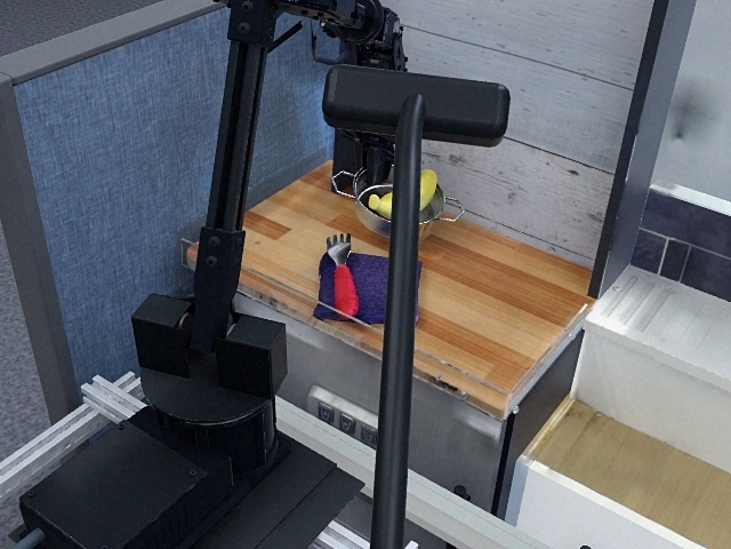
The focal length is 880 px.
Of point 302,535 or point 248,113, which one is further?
point 302,535

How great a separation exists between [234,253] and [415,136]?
0.26 m

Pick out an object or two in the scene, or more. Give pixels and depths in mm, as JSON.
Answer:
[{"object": "fork", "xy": [351, 302], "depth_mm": 851}]

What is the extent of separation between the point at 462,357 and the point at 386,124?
0.44 meters

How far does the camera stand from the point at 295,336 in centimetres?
93.5

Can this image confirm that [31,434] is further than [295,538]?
Yes

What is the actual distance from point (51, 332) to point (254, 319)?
1.142 feet

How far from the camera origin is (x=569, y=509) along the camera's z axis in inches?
34.14

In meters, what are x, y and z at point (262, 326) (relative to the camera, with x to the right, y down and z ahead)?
(-0.073, 0.037, 0.623)

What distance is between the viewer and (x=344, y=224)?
1004mm

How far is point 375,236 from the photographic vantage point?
0.99m

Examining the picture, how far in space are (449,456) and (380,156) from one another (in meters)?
0.32

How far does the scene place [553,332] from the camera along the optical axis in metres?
0.86

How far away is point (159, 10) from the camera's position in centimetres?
87.5

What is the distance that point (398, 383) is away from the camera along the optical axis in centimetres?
32.2

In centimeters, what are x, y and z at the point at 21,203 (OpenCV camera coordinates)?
(-31.1, -6.4, 79.5)

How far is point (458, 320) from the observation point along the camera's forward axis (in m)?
0.87

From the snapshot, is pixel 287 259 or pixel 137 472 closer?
pixel 137 472
